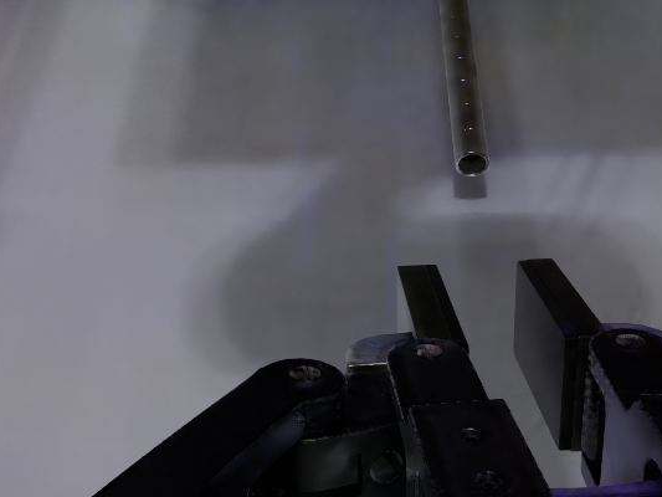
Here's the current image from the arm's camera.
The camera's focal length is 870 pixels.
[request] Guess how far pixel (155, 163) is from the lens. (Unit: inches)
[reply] 25.1 inches
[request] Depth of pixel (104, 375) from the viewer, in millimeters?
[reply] 523 millimeters
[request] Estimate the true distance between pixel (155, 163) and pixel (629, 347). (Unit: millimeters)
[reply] 544 millimeters
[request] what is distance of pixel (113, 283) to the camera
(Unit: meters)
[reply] 0.567 meters
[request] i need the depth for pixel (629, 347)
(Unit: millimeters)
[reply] 127 millimeters
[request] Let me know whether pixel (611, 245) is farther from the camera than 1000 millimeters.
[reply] No
